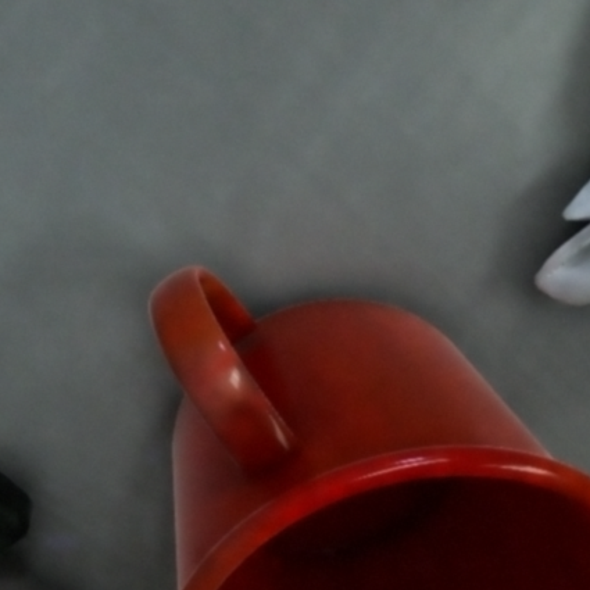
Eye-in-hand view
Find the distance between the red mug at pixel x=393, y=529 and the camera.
21.9 cm
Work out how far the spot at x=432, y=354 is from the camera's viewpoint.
16.6 cm
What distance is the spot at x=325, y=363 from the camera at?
15.7 cm
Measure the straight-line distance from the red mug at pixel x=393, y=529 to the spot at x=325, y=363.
8.4 cm
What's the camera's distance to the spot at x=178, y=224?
18.0 cm
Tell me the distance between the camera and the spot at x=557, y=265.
18.6 cm
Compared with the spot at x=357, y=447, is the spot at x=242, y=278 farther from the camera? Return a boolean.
True
